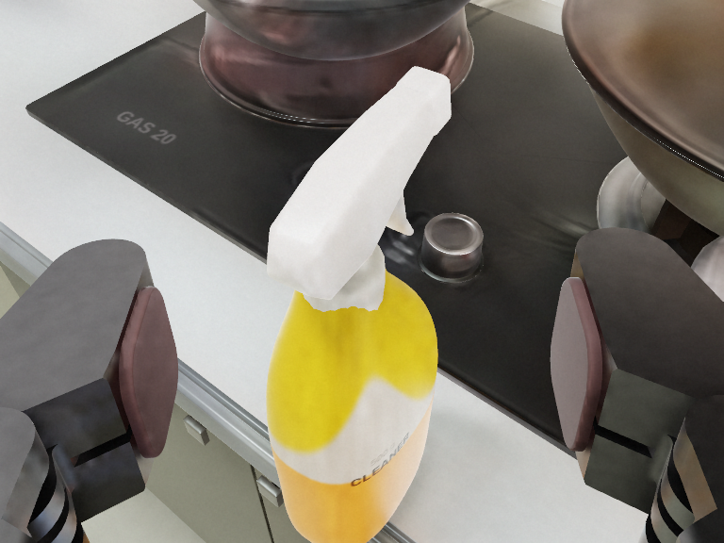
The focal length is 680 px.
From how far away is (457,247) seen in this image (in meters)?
0.46

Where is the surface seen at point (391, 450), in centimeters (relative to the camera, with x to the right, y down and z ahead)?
(1.3, 7.6, 29.0)

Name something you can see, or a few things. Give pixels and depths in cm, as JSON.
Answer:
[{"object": "yellow-orange spray bottle", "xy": [335, 419], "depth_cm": 25.4}, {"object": "cooktop knob", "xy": [447, 258], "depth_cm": 45.9}]

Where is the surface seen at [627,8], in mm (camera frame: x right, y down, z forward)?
(155, -154, 396)

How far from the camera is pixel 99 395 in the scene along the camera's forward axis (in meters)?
0.12

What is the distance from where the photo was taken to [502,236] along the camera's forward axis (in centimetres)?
50.4

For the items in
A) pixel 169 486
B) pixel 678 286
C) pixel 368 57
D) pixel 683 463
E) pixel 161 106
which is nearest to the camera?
pixel 683 463

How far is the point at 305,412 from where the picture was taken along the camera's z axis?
25.6cm

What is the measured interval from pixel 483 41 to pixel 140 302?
2.024ft

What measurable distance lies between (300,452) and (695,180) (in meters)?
0.24

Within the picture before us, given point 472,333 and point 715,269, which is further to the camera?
point 472,333

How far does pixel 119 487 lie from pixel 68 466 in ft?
0.04

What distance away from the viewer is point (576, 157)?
22.17 inches

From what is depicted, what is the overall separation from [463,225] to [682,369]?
14.21 inches

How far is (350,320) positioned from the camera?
233mm

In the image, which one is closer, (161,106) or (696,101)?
(696,101)

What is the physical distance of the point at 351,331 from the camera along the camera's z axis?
23.6 cm

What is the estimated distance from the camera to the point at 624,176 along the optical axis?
21.22 inches
